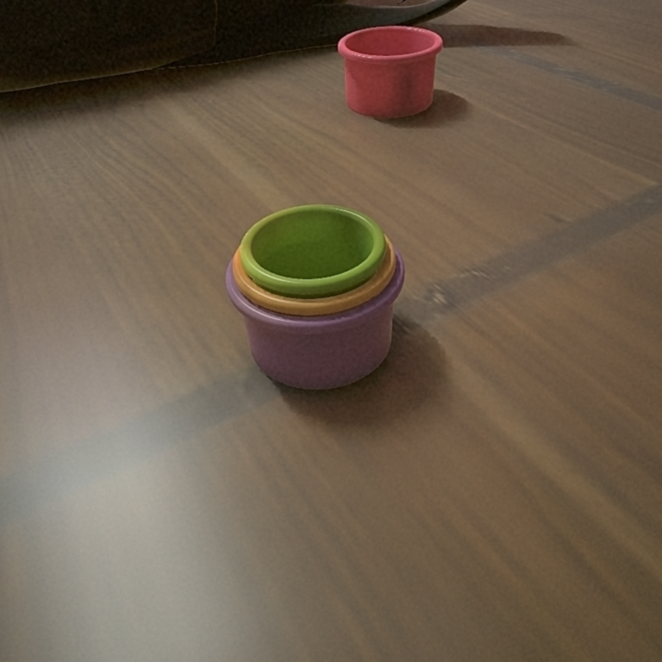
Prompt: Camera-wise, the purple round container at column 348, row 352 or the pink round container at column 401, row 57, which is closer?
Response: That's the purple round container.

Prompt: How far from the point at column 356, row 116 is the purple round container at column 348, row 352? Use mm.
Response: Close to 243 millimeters.

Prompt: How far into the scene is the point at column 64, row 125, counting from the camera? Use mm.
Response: 406 millimeters, roughly.

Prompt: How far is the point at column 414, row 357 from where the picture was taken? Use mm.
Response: I'd estimate 222 millimeters.

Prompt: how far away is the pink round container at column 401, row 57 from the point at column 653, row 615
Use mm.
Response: Looks like 320 millimeters.

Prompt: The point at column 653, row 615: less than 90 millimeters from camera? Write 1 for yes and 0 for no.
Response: 0

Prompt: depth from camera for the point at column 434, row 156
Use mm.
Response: It's 344 millimeters away.

